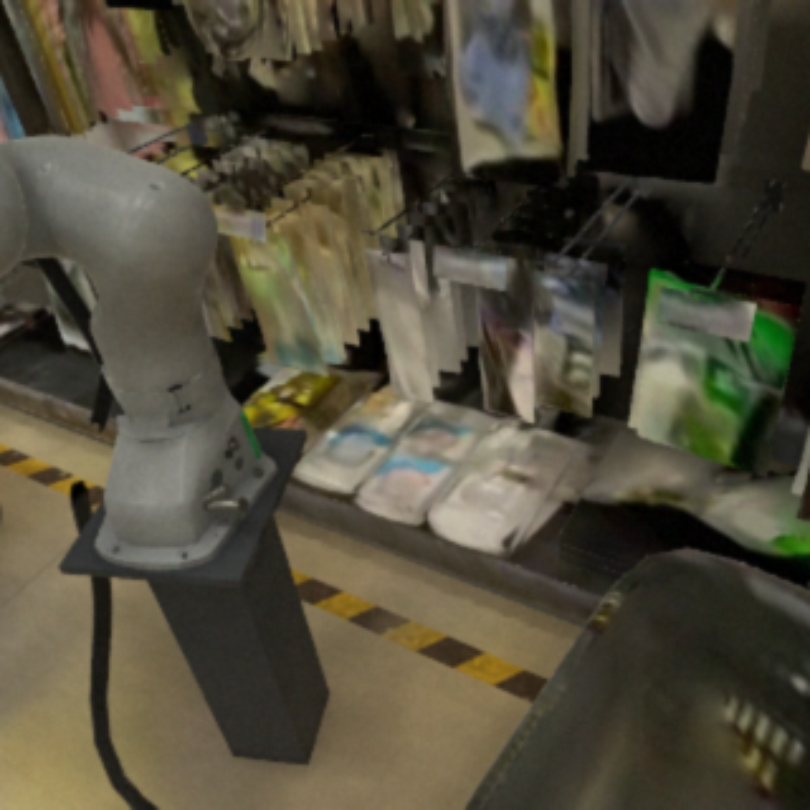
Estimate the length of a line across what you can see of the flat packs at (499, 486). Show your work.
True size ≈ 15.4 cm
Endpoints: (463, 464), (538, 511)
Apparent size = √((538 − 463)² + (511 − 464)²) = 89 px
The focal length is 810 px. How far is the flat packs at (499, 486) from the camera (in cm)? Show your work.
Distance from the camera = focal length × true size / apparent size = 810 × 15.4 / 89 = 140.2 cm
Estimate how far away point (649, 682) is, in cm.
102.8
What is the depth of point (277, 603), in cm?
105.1
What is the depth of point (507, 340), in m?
1.093
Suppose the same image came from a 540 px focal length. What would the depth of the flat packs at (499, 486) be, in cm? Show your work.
Distance from the camera = focal length × true size / apparent size = 540 × 15.4 / 89 = 93.4 cm
